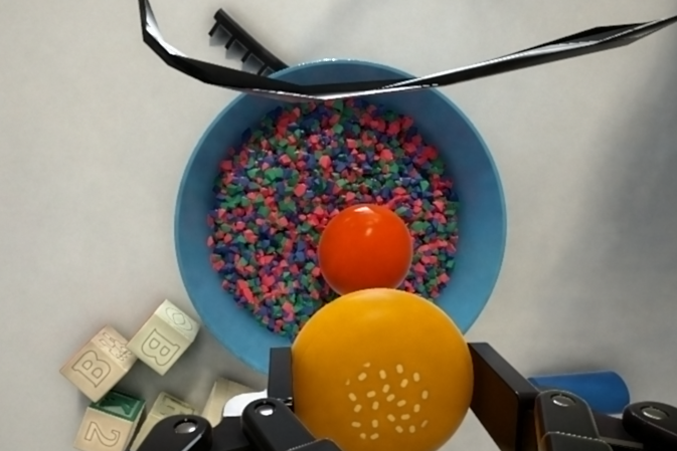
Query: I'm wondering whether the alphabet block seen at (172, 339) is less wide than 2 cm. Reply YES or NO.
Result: NO
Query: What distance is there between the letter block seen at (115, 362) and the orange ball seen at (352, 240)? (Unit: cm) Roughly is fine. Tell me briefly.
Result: 17 cm
